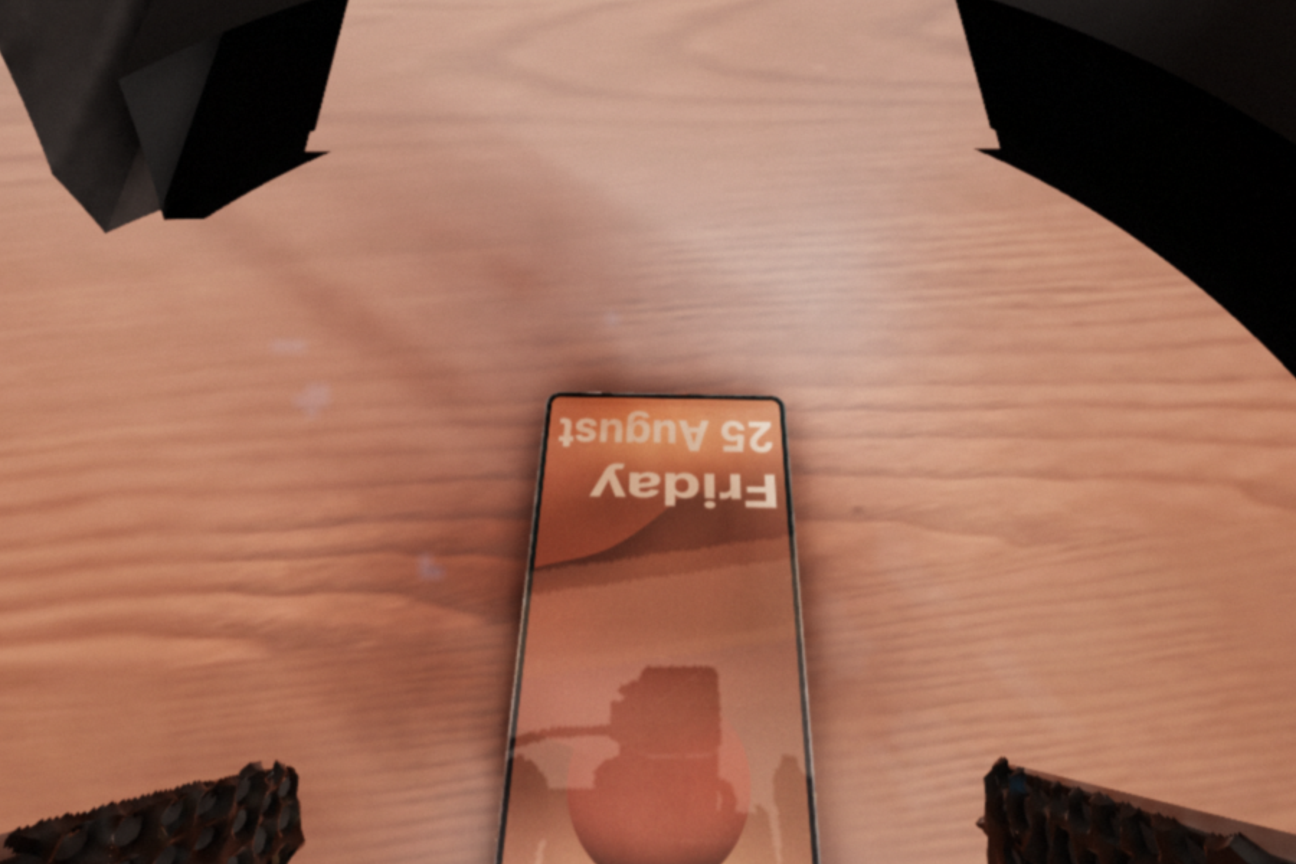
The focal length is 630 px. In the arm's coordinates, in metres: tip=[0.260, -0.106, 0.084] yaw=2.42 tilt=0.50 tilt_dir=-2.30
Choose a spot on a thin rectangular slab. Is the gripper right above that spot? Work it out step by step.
Thin rectangular slab: pixel (702, 810)
Going straight down, the gripper lands at: (646, 784)
Gap right in the picture: about 0.014 m
Gap up in the picture: about -0.005 m
Picture right, in the arm's axes = (cos(yaw), sin(yaw)) = (cos(2.42), sin(2.42)) = (-0.751, 0.661)
Picture up, in the arm's axes = (-sin(yaw), cos(yaw)) = (-0.661, -0.751)
Move = gap right * picture right + gap up * picture up = 0.014 * (-0.751, 0.661) + (-0.005) * (-0.661, -0.751) = (-0.007, 0.013) m
Target = tip + move = (0.260, -0.106) + (-0.007, 0.013) = (0.253, -0.093) m
Distance to move = sqrt((-0.007)^2 + 0.013^2) = 0.015 m
Lined up (within 0.02 m)? 0.015 < 0.02, so yes
